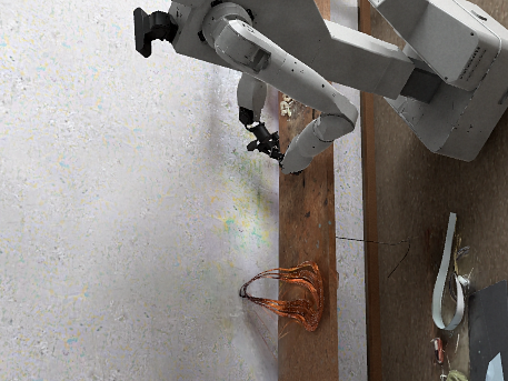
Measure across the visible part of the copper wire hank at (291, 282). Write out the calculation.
Real size ≈ 23.4 cm
Opposite edges: (275, 314), (301, 263)
Apparent size = √((301 - 275)² + (314 - 263)²) = 57 px
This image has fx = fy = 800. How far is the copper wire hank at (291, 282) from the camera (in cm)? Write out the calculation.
Depth = focal length · real size / apparent size = 800 · 23.4 / 57 = 328.4 cm
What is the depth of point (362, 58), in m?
2.824
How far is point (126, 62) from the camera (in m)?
3.184
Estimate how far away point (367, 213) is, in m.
3.454
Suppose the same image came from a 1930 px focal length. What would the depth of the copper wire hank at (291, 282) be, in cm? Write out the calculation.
Depth = focal length · real size / apparent size = 1930 · 23.4 / 57 = 792.3 cm
